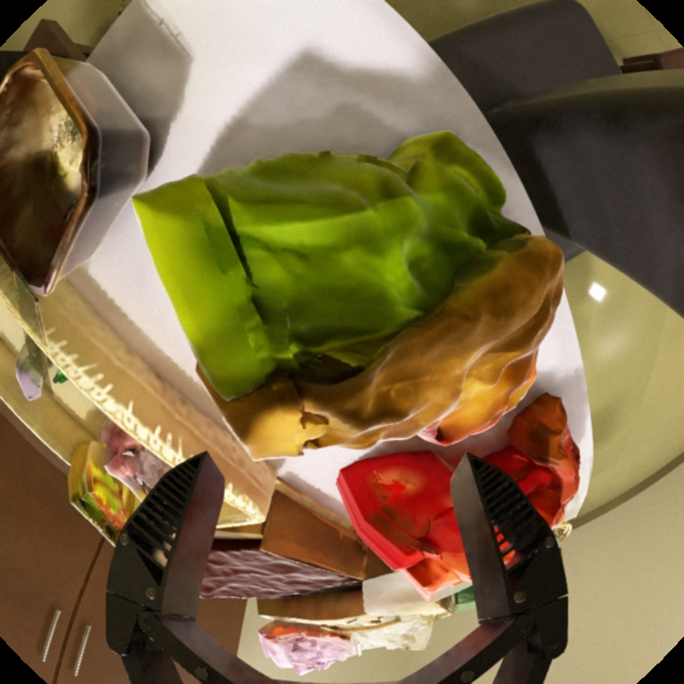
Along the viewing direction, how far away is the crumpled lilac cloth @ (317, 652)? 31.2 centimeters.
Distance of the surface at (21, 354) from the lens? 21.6 centimeters.
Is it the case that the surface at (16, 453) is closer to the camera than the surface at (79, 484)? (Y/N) N.
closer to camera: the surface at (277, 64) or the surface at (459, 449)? The surface at (277, 64).
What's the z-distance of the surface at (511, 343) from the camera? 13.5 centimeters.
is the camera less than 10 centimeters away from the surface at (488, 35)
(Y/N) N.
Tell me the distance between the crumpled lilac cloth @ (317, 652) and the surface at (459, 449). 41.3 centimeters.
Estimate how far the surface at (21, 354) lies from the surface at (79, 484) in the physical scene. 16.0 centimeters.
